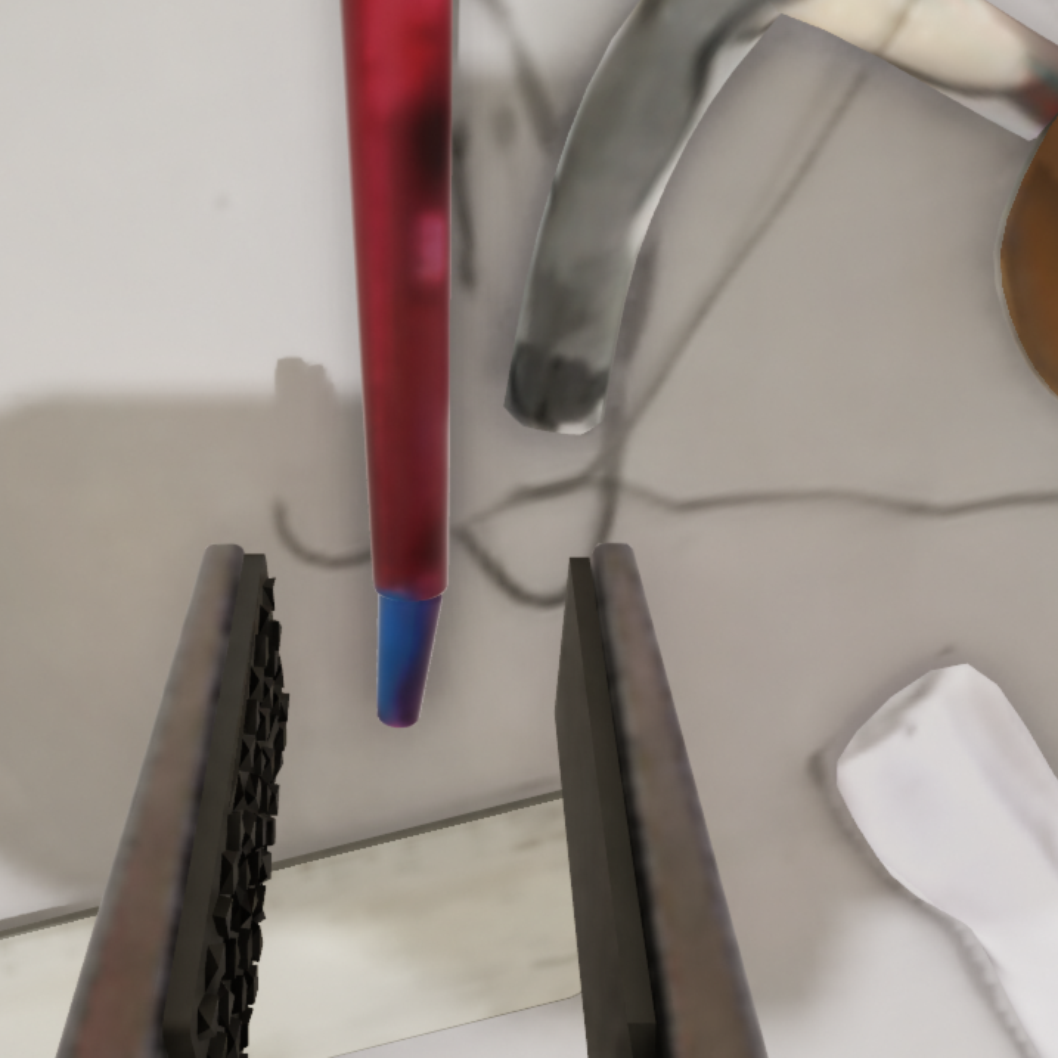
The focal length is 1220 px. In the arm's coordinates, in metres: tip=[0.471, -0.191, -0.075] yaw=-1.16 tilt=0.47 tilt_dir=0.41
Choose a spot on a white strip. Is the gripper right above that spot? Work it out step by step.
White strip: pixel (962, 807)
Where the gripper would land: (421, 566)
Gap right in the picture ~ 0.075 m
Gap up in the picture ~ -0.036 m
Picture right, in the arm's axes = (cos(yaw), sin(yaw)) = (cos(-1.16), sin(-1.16)) = (0.399, -0.917)
Picture up, in the arm's axes = (-sin(yaw), cos(yaw)) = (0.917, 0.399)
Move = gap right * picture right + gap up * picture up = 0.075 * (0.399, -0.917) + (-0.036) * (0.917, 0.399) = (-0.003, -0.083) m
Target = tip + move = (0.471, -0.191) + (-0.003, -0.083) = (0.468, -0.274) m
Distance to move = sqrt((-0.003)**2 + (-0.083)**2) = 0.083 m
Lined up (within 0.02 m)? 0.083 >= 0.02, so no
